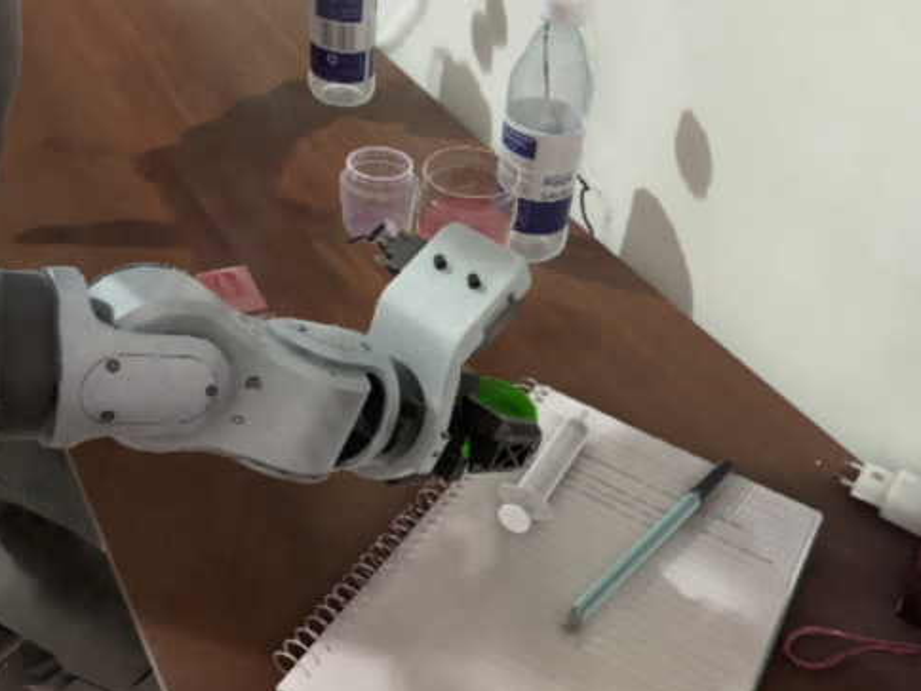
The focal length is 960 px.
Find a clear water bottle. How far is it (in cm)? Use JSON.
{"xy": [548, 117], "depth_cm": 71.3}
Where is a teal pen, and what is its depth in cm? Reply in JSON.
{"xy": [619, 570], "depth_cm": 53.1}
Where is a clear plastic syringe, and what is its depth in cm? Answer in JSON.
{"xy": [554, 459], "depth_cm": 57.5}
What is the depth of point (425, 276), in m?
0.43
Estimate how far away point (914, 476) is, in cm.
63.3
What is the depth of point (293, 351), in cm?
35.2
